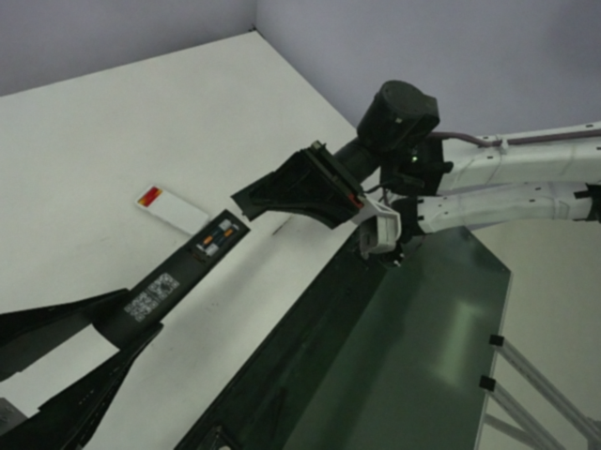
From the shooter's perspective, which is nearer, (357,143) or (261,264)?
(357,143)

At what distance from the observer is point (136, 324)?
0.545 feet

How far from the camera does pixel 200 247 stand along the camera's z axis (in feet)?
0.666

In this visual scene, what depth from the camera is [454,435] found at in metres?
0.429

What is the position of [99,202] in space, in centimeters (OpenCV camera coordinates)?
(-38.8, -4.4, 36.8)

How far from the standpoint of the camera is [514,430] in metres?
0.686

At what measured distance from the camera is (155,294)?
0.177 m

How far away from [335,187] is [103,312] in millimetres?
247

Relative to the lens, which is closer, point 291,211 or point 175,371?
point 291,211

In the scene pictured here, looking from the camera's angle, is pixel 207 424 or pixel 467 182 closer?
pixel 467 182

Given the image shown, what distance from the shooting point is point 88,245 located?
34.3 centimetres

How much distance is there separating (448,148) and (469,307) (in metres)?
0.547

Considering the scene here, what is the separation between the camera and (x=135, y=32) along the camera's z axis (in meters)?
0.469

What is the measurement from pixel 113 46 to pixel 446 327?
110.0 centimetres

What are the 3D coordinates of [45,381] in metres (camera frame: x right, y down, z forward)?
(-0.373, 0.229, 0.279)

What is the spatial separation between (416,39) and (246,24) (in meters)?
0.561

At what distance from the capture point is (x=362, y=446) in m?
0.370
